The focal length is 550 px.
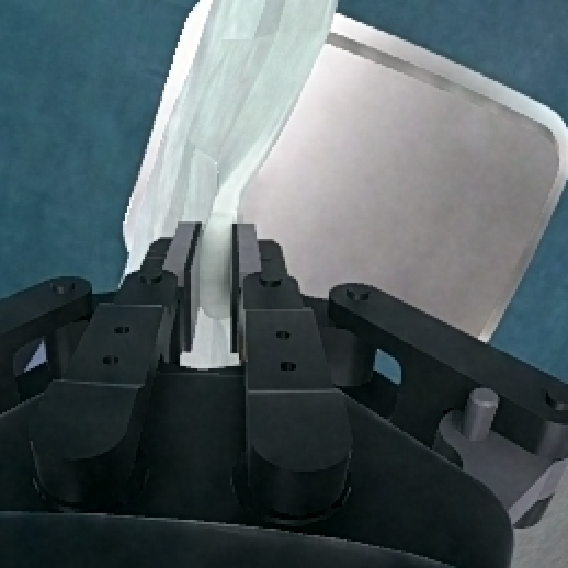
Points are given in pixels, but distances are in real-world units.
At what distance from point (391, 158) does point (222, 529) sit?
28.7 cm

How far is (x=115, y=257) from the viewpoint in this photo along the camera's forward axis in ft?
1.07

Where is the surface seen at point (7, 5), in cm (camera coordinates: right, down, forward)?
(-15.7, -15.8, 25.6)

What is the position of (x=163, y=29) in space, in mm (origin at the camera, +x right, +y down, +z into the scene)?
(-65, -139, 272)

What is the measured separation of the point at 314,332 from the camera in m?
0.09

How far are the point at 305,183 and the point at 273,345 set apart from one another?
0.22 metres

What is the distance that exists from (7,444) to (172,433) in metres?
0.02

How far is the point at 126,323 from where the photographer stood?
8.8 cm

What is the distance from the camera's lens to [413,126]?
0.29 metres

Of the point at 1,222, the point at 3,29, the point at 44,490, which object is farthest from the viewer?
the point at 1,222

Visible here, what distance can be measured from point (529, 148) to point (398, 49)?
99 mm

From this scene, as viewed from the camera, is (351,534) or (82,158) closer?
(351,534)

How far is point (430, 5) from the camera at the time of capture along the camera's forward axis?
27.6cm

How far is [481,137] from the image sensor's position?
0.30m

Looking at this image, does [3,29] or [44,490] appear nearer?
[44,490]

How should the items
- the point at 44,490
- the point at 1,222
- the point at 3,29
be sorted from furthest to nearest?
the point at 1,222, the point at 3,29, the point at 44,490

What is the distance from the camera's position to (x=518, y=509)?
0.07 metres

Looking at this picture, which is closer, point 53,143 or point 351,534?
point 351,534

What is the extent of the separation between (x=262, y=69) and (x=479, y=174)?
17.5cm

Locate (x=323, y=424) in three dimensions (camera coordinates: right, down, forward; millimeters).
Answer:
(5, 17, 65)

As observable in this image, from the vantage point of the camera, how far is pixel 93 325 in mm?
86

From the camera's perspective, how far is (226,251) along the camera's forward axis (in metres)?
0.15

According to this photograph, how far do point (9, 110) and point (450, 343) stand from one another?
0.29 metres
